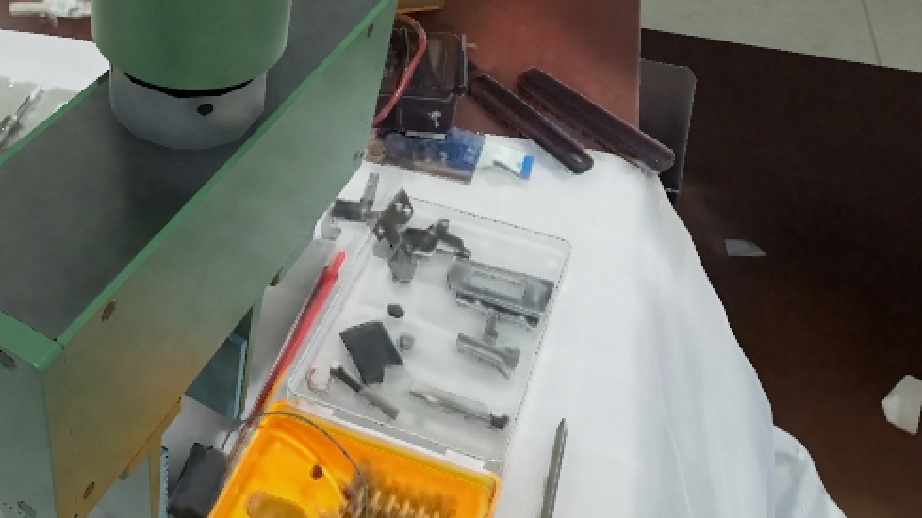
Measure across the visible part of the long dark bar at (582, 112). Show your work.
Real span ≈ 9.8 cm
Opposite edges: (519, 73), (670, 167)
Apparent span = √((670 - 519)² + (167 - 73)²) = 178 px
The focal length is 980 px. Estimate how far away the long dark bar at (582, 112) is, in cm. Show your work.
Distance = focal length · real span / apparent span = 980 · 9.8 / 178 = 54.0 cm
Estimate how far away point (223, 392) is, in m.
0.345
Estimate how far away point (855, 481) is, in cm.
119.3
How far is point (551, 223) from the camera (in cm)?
46.6
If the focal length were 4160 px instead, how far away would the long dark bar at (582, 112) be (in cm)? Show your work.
Distance = focal length · real span / apparent span = 4160 · 9.8 / 178 = 229.0 cm
